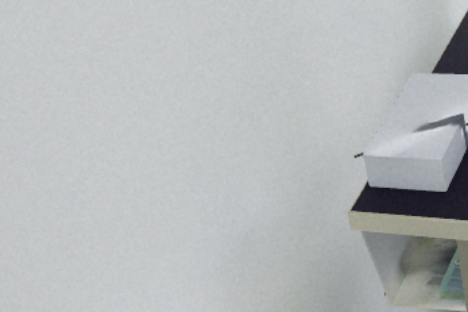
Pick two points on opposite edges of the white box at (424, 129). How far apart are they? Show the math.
True size ≈ 14.2 cm
Edges: (388, 112), (466, 149)
Apparent size = √((466 - 388)² + (149 - 112)²) = 86 px
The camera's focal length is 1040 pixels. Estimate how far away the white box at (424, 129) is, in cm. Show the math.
Distance = focal length · true size / apparent size = 1040 · 14.2 / 86 = 171.7 cm
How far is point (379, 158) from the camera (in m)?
1.619
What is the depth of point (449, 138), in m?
1.617
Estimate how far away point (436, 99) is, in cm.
173.0
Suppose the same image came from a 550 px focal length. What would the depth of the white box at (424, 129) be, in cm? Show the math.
Distance = focal length · true size / apparent size = 550 · 14.2 / 86 = 90.8 cm
